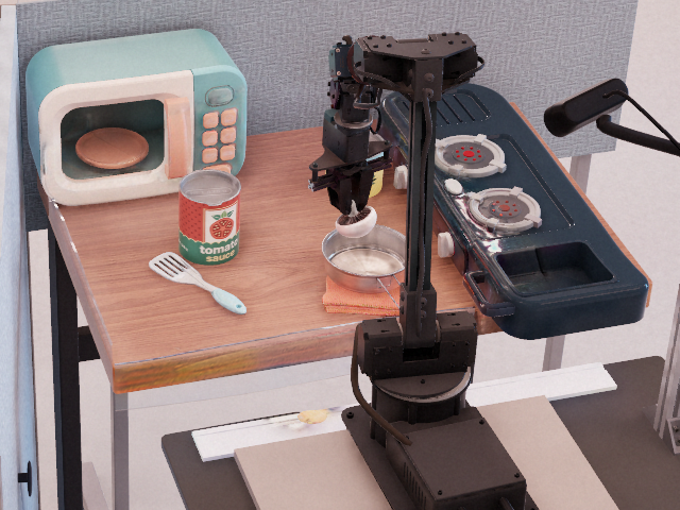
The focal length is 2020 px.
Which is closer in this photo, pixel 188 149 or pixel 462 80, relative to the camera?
pixel 462 80

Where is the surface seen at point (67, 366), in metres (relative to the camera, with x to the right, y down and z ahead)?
(-0.325, 0.132, 2.404)

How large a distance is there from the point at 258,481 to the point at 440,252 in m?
0.413

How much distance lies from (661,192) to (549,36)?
4.149 feet

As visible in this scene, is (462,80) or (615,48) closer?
(462,80)

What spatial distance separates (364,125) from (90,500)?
3.363ft

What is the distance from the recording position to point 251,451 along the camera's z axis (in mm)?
1905

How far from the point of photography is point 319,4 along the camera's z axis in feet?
7.608

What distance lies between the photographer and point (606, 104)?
5.804 ft

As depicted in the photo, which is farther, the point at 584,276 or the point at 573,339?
the point at 573,339

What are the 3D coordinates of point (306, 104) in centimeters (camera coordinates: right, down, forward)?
(-4.0, -17.8, 239.1)

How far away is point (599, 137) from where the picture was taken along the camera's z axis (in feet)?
8.413

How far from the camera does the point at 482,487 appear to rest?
177.2 centimetres

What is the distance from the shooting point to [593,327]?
2.094 meters

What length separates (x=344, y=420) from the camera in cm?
191.5

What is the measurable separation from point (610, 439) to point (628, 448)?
21mm

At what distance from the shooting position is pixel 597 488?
1.887 meters
